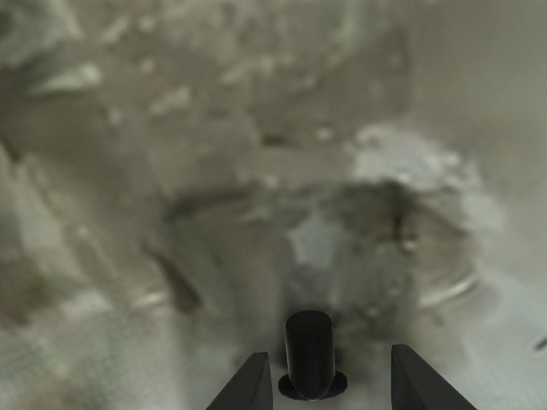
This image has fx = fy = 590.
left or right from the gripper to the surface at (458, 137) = Right.
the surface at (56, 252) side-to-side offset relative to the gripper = 0.051 metres to the left.
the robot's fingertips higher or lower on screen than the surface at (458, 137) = Lower.
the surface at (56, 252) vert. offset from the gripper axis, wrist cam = 0.023 metres up.
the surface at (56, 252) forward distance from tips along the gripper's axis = 0.010 metres.
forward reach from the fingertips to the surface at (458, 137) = 0.010 metres.
